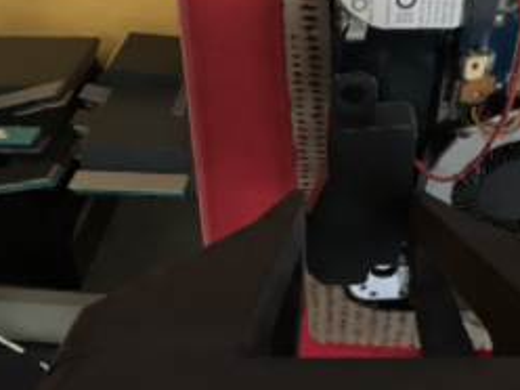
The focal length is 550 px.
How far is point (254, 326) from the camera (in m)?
0.061
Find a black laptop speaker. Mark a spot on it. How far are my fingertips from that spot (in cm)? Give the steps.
Where the fingertips would meet: at (356, 211), depth: about 13.4 cm
Black laptop speaker: at (342, 237), depth: about 13.6 cm
Forward = object depth - fingertip depth = 13.6 - 13.4 = 0.2 cm
Right of the fingertips: about -0.3 cm
Down from the fingertips: about 0.7 cm
Straight-line distance = sqrt(forward^2 + right^2 + down^2) = sqrt(0.2^2 + (-0.3)^2 + 0.7^2) = 0.8 cm
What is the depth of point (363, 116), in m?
0.115
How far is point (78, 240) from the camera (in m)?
1.094
